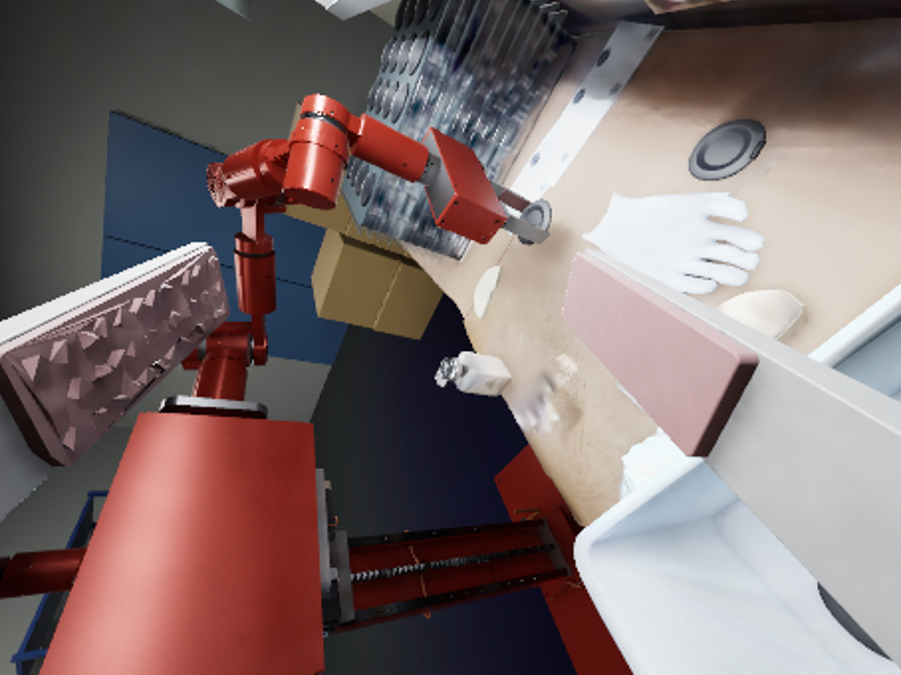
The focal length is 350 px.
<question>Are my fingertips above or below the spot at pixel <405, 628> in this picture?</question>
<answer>Above.</answer>
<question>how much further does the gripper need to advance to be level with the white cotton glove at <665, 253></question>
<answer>Around 29.9cm.</answer>
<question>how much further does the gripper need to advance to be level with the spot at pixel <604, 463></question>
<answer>Around 20.5cm.</answer>
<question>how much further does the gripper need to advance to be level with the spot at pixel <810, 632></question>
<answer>Around 2.5cm.</answer>
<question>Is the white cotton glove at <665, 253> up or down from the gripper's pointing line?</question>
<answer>Down.</answer>
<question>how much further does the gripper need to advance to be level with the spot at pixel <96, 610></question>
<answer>Around 8.7cm.</answer>
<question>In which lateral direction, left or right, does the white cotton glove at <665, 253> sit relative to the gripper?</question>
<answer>Right.</answer>
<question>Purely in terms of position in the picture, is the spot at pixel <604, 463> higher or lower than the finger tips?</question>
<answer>Lower.</answer>
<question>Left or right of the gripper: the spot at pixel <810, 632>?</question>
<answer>Right.</answer>
